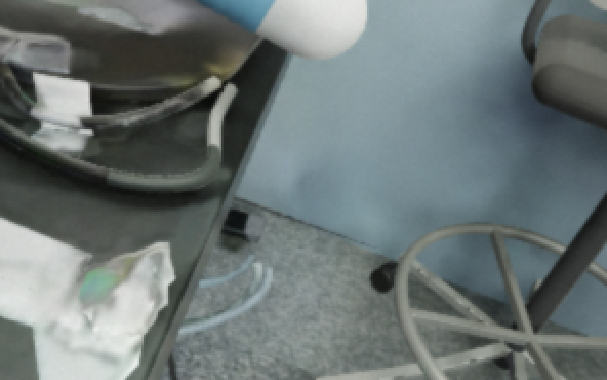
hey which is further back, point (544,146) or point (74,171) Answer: My answer is point (544,146).
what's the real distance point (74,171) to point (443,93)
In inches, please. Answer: Roughly 42.9 inches.
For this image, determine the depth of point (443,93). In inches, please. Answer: 46.0 inches.
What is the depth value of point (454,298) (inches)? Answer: 49.2 inches from the camera.
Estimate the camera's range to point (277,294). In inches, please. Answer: Roughly 50.2 inches from the viewpoint.
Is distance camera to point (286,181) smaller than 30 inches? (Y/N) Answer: N
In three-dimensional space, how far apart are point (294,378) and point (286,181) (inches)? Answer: I'd say 18.2 inches.
